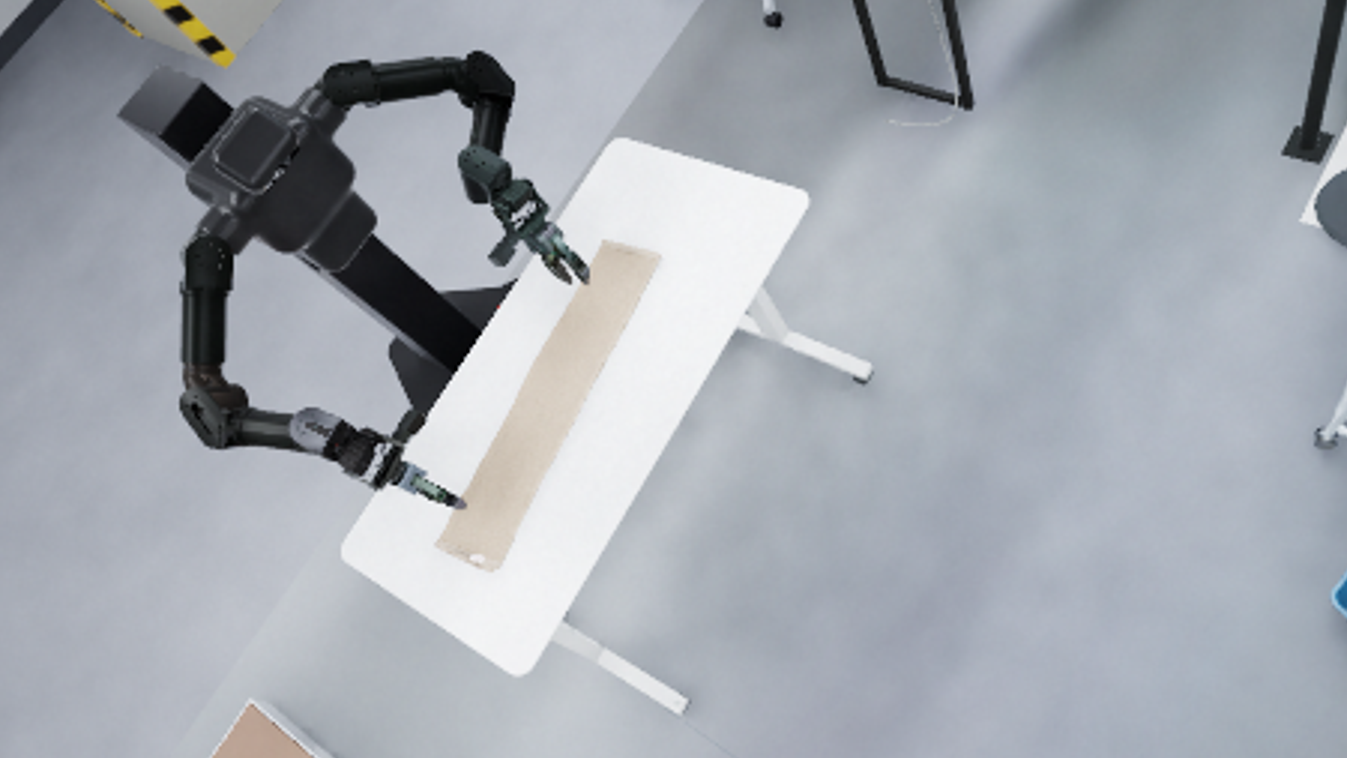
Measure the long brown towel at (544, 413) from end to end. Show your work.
Actual span ~ 79.6 cm
Opposite edges: (464, 562), (635, 246)
Apparent span = sqrt((635 - 464)**2 + (562 - 246)**2) = 359 px
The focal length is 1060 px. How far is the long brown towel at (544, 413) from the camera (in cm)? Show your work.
Depth = focal length * actual span / apparent span = 1060 * 79.6 / 359 = 235.0 cm
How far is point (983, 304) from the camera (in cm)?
297.6
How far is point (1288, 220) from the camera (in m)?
2.79
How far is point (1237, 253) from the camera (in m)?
2.80
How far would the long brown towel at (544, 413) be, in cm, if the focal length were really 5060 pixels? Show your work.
Depth = focal length * actual span / apparent span = 5060 * 79.6 / 359 = 1121.9 cm
